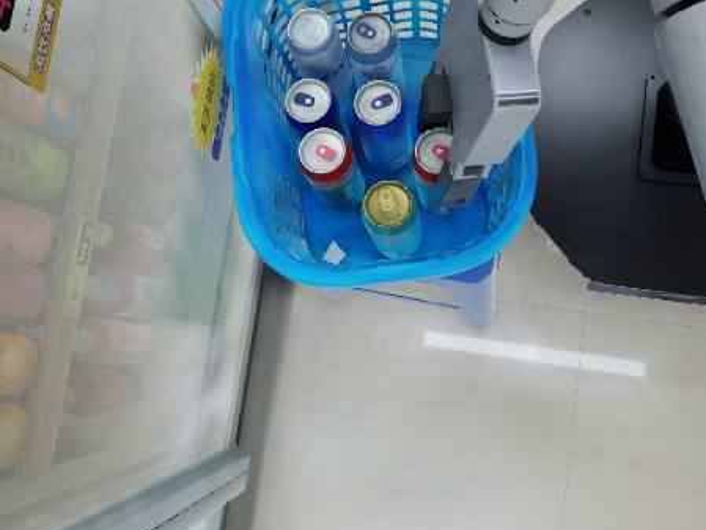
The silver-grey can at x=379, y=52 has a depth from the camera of 85.0 centimetres.
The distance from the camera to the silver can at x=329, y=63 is 90.2 centimetres.
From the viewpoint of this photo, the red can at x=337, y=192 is 89.0 centimetres away.
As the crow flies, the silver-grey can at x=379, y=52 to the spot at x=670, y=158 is 50.5 centimetres.
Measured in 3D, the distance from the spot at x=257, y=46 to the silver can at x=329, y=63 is 10.4 centimetres.
